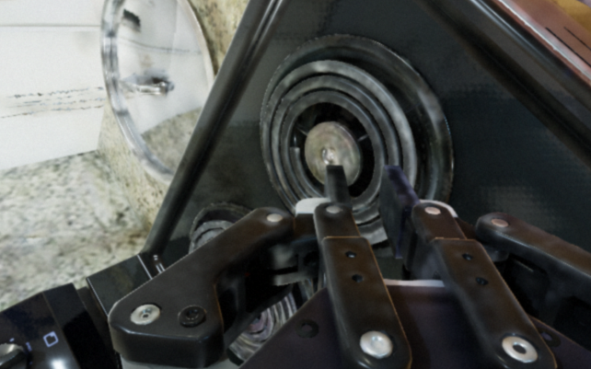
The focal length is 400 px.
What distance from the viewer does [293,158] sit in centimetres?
34.4

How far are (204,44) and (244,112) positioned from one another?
0.423 feet

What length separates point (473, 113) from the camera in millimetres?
248

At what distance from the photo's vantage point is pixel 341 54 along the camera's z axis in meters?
0.302

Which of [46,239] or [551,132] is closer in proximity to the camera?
[551,132]

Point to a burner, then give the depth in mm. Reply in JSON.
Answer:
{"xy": [281, 167], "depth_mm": 359}

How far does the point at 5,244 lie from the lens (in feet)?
2.088

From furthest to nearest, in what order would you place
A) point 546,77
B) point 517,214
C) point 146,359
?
point 517,214 > point 546,77 > point 146,359

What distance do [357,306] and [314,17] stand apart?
0.276 meters

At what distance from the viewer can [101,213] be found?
0.742 m

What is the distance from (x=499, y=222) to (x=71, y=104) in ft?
3.138

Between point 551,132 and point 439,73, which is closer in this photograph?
point 551,132

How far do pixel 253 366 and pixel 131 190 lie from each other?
0.747 m

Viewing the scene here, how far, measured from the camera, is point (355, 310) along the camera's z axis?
3.08 inches

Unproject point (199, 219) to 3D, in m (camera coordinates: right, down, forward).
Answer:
(-0.121, 0.044, 0.499)

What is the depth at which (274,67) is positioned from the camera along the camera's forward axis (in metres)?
0.350

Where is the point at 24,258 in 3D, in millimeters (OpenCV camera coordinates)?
(-433, 117, 637)

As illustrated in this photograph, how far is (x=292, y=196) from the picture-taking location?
35.8cm
